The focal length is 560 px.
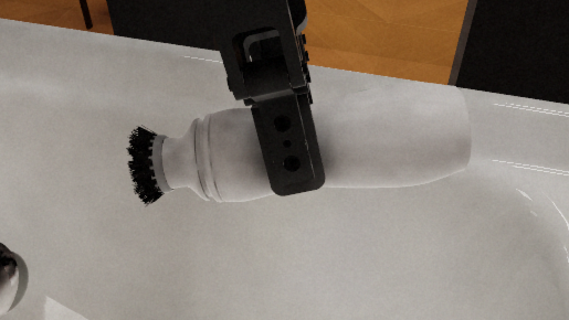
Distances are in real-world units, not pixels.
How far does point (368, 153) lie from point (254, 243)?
25.4cm

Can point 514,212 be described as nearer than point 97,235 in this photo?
Yes

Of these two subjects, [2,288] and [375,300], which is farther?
[375,300]

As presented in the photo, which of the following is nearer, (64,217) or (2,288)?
(2,288)

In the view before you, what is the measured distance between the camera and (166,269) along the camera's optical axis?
469 millimetres

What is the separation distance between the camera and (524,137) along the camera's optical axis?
41.8 centimetres

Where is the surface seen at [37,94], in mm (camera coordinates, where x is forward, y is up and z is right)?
(491, 58, -217)

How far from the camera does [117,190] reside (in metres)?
0.48

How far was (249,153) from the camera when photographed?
22.7cm

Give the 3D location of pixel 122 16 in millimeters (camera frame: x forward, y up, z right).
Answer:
(709, 182, -205)

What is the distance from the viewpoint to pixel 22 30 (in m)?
0.50

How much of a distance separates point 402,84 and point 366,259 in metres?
0.23

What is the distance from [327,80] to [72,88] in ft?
0.73

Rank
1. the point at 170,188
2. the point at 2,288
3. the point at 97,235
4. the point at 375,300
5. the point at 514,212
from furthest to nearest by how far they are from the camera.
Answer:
the point at 97,235
the point at 375,300
the point at 514,212
the point at 170,188
the point at 2,288

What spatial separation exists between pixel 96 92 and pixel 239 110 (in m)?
0.29

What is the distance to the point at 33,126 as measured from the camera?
0.49 metres

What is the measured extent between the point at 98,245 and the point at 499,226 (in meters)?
0.33

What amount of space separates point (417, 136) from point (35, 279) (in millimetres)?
381

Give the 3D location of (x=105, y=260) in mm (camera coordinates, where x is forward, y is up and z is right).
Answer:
(477, -87, -154)

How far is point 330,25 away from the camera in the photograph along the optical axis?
209.5 centimetres

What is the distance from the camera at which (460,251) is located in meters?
0.41

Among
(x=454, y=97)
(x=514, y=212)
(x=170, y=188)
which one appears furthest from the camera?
(x=514, y=212)

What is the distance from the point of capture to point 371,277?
43.4cm
